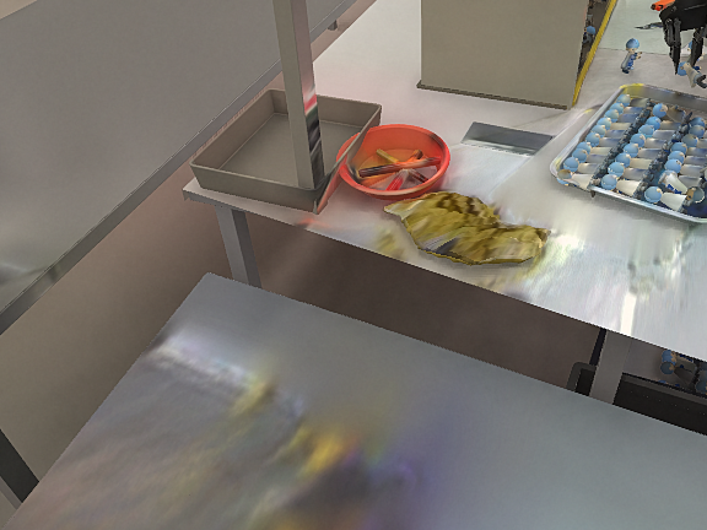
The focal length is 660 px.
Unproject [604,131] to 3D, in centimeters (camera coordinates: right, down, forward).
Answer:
(41.8, -22.2, 108.7)

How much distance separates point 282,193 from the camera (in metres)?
1.010

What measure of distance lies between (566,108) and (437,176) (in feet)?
1.138

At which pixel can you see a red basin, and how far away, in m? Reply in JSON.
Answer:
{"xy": [379, 162], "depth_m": 1.107}

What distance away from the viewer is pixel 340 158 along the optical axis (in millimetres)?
1036

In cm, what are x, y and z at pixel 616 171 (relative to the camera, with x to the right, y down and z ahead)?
(40.4, -14.4, 100.1)

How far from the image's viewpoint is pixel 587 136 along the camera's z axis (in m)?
1.079

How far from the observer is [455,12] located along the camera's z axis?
1175 millimetres

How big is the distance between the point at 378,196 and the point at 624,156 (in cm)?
39.0

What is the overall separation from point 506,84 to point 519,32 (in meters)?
0.101

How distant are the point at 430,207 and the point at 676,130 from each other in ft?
1.476

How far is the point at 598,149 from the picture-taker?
1.043 metres

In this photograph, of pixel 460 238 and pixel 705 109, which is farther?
pixel 705 109

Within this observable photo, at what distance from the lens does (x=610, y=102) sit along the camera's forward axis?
3.824ft

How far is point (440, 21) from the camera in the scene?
1.198m

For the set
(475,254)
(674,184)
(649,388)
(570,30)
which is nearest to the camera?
(475,254)

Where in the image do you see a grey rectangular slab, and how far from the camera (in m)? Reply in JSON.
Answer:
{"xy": [494, 133], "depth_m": 1.153}

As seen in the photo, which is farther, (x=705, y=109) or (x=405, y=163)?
(x=705, y=109)

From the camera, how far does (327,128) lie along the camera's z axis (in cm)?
120.1
